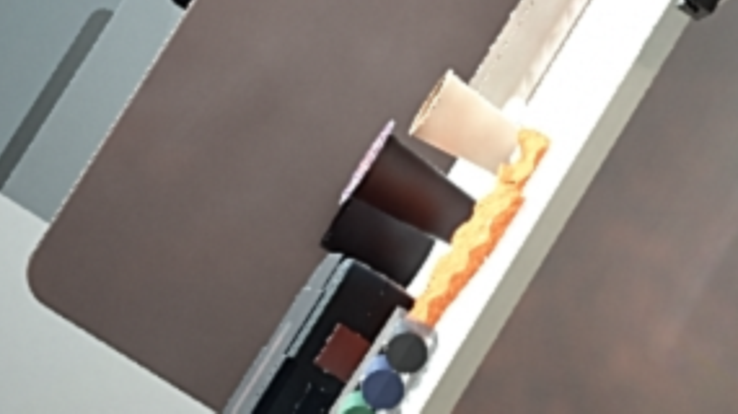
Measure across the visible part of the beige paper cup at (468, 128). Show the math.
Physical span ≈ 6.2 cm
Edges: (452, 155), (487, 101)
Apparent span = √((487 − 452)² + (155 − 101)²) = 64 px
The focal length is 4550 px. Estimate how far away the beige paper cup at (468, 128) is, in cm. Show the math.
Depth = focal length × physical span ÷ apparent span = 4550 × 6.2 ÷ 64 = 440.8 cm
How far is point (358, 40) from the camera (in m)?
4.609
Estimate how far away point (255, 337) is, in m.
4.548
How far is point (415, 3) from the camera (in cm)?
462.6
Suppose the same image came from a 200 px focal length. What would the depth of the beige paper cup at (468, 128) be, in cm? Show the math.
Depth = focal length × physical span ÷ apparent span = 200 × 6.2 ÷ 64 = 19.4 cm
